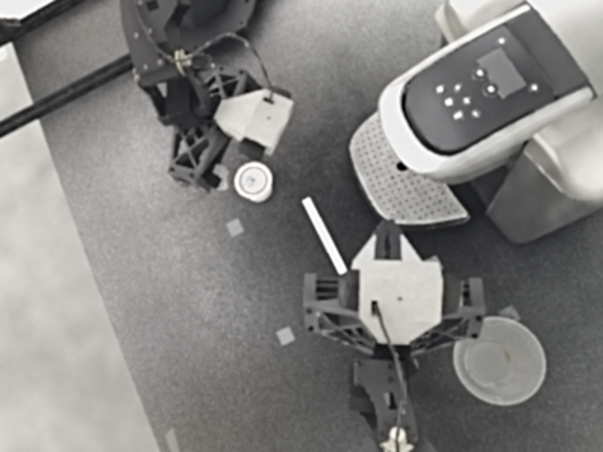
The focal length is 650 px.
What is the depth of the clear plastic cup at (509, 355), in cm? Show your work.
Physical size ≈ 9.7 cm
Edge pixels: (469, 389), (534, 335)
Apparent size = √((534 - 469)² + (389 - 335)²) = 85 px
Distance from the camera = focal length · physical size / apparent size = 650 · 9.7 / 85 = 74.2 cm
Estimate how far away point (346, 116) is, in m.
0.957
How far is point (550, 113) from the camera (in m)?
0.565
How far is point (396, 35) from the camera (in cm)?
97.2
